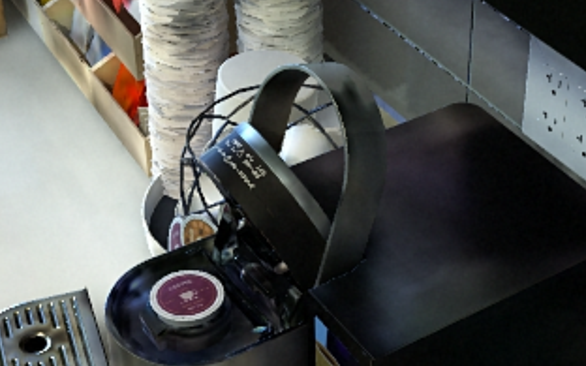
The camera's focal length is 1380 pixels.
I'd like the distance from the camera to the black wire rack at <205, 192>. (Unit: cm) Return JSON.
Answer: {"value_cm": 122.7}
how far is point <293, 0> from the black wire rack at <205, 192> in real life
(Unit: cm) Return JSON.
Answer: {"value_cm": 23.1}
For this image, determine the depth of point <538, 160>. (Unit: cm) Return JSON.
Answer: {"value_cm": 102.9}
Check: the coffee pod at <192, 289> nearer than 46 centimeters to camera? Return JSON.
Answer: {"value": false}
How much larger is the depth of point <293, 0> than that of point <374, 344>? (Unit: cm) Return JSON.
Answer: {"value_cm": 46.1}
